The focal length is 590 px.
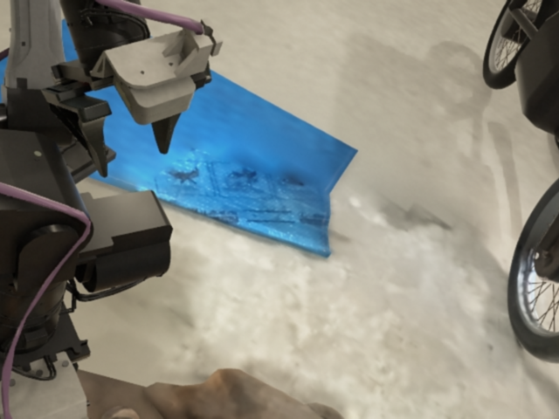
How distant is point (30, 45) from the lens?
0.633 m

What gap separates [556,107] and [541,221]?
0.331 metres

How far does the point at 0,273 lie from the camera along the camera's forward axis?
1.177 feet

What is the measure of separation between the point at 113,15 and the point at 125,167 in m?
1.082

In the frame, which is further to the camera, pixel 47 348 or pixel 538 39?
pixel 538 39

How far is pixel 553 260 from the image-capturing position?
4.580 ft

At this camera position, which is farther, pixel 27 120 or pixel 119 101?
pixel 119 101

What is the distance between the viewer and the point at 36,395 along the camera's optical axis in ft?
1.465

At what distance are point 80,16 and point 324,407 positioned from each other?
0.502 m

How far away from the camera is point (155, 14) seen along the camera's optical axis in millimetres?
339

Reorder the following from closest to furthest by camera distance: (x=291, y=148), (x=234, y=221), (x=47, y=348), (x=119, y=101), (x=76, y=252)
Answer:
(x=76, y=252) < (x=47, y=348) < (x=234, y=221) < (x=119, y=101) < (x=291, y=148)

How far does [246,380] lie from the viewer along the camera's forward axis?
2.250ft

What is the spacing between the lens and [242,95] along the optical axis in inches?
70.76

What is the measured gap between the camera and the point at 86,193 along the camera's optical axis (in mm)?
431

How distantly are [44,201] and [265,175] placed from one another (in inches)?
50.81

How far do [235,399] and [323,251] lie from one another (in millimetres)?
841

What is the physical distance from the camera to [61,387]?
457mm

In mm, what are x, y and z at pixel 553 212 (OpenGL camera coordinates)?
(736, -8, -1581)

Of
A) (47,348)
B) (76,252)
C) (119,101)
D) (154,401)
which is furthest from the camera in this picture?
(119,101)

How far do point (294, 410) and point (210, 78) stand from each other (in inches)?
16.65

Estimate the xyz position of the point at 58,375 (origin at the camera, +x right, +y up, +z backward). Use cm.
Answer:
(-17.1, -12.9, -46.5)

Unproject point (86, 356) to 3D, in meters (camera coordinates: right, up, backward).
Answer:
(-0.160, -0.122, -0.494)

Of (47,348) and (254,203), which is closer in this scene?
(47,348)
